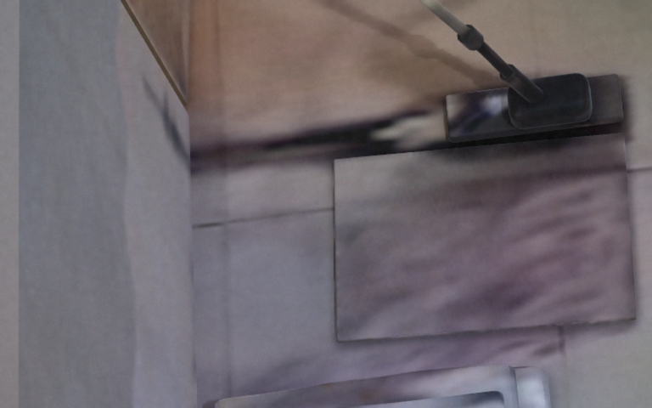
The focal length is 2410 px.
Operator: So how far away from us is the black stand at (508, 113) in this picture (m)? Just the number.
Robot: 2.93
Operator: For this image, determine the depth of the stained board at (529, 200). Measure in m. Just the number.
Robot: 2.92
Operator: What does the stained board at (529, 200) measure lengthwise (m)? Just the number.
Robot: 0.36
